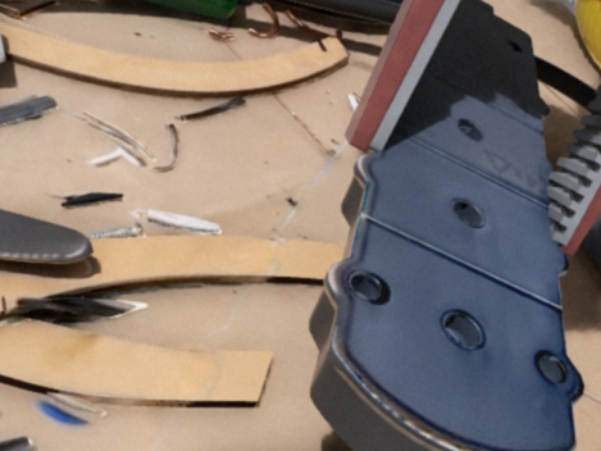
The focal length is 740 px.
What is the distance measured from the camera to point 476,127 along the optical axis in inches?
7.22

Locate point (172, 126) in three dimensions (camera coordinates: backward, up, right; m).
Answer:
(-0.242, 0.031, -0.039)

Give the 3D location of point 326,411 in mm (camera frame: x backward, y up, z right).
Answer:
(-121, -30, 4)

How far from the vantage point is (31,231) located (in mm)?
184

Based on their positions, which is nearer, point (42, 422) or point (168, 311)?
point (42, 422)

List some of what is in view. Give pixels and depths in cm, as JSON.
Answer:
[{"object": "dark grey housing cover", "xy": [456, 262], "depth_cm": 14.2}, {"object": "curved tan strip", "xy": [99, 376], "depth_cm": 17.5}]

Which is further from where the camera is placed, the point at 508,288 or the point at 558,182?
the point at 558,182

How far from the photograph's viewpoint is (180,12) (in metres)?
0.29

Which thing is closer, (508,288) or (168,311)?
(508,288)

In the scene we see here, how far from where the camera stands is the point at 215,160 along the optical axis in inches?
9.41

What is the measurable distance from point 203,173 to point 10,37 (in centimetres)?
7.3

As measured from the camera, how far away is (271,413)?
0.18 meters

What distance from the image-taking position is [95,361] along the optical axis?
0.581 ft

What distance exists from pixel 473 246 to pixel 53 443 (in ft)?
0.31

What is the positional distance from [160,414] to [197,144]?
95mm

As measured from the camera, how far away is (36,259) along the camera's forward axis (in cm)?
18.0

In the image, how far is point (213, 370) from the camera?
0.18 m

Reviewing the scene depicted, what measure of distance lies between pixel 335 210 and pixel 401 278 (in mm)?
108
